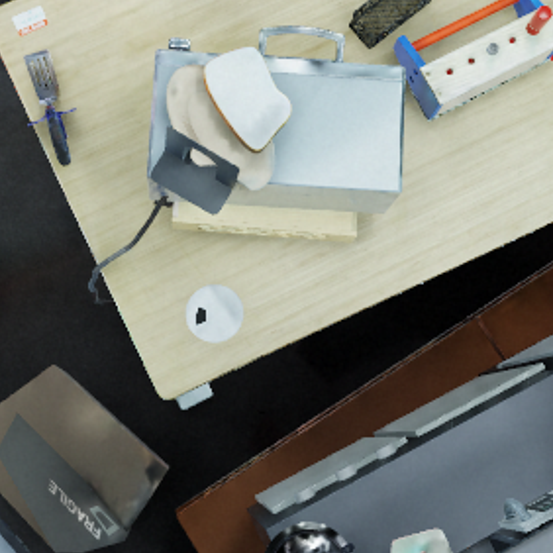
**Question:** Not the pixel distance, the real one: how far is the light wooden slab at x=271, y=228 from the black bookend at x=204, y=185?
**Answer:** 0.22 m

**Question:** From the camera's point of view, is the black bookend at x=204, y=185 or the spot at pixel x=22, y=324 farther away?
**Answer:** the spot at pixel x=22, y=324

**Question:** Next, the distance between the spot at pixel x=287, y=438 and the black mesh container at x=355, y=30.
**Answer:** 1.10 m

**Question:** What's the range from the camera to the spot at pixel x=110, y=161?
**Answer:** 2.20 m

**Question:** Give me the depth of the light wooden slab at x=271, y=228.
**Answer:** 2.14 m

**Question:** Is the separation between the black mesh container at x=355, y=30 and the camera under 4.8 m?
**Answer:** yes

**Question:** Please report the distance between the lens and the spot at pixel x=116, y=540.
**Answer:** 2.73 m

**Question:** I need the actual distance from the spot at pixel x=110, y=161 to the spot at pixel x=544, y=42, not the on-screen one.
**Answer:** 0.75 m

